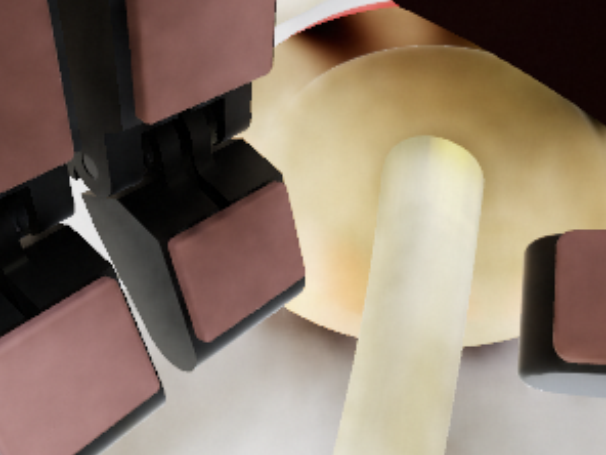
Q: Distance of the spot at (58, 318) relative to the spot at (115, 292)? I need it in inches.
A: About 0.3 inches apart.
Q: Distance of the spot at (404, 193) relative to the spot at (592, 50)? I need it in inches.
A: About 6.1 inches apart.
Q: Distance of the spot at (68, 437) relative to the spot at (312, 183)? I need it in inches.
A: About 4.0 inches apart.
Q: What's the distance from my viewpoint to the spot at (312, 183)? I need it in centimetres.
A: Its depth is about 19.0 centimetres.
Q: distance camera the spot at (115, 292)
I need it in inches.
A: The depth is 4.2 inches.
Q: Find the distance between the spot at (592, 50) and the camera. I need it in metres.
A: 0.018 metres, roughly.
